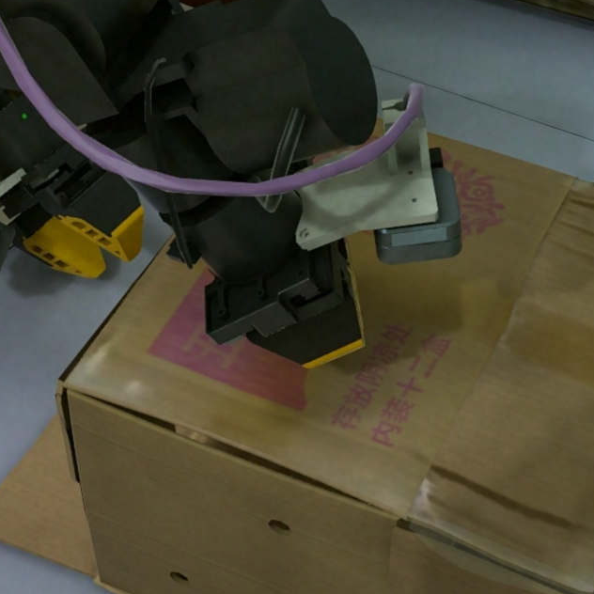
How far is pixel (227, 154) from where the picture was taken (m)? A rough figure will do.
0.62 m or so.

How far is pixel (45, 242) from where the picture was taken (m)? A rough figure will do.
1.08 m or so.

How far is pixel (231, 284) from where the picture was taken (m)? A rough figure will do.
0.70 m or so.

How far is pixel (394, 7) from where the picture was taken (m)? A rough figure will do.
1.39 m or so.

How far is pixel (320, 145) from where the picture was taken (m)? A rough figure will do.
0.60 m or so.

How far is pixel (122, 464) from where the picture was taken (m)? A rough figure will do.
0.80 m or so.

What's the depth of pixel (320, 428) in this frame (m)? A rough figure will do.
About 0.76 m from the camera.

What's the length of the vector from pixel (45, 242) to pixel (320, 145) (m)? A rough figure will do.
Somewhere around 0.51 m.

